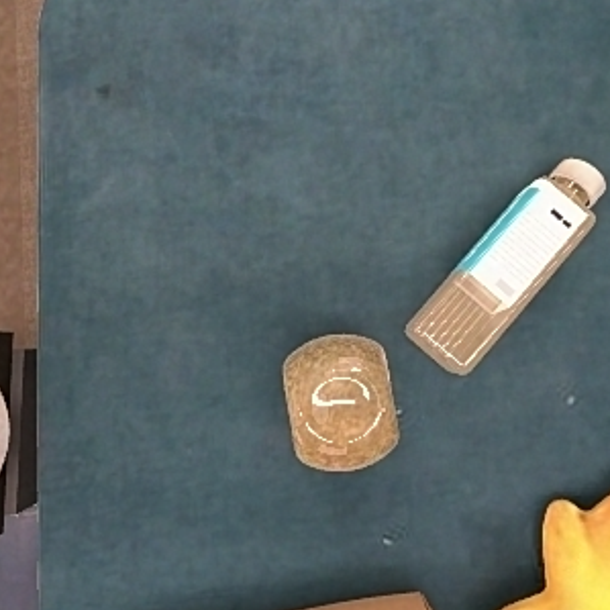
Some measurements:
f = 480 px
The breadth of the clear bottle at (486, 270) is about 0.059 m.
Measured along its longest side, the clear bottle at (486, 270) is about 0.187 m.
